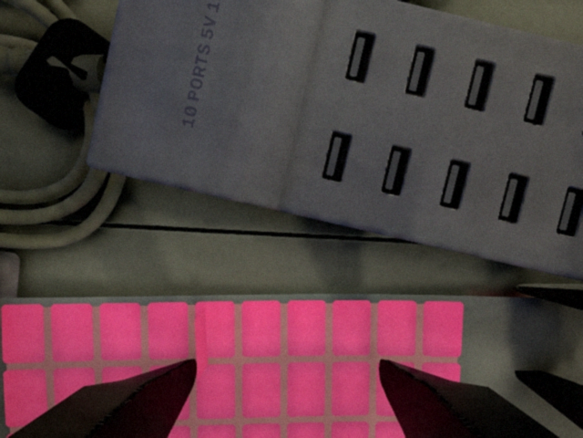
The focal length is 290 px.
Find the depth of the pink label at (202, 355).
3.6 inches
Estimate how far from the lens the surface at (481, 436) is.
1.7 inches
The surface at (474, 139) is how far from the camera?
3.0 inches
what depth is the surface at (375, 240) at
3.9 inches
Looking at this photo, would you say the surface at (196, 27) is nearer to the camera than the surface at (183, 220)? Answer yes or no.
yes
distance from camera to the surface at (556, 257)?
3.0 inches
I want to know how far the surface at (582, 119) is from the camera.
3.0 inches
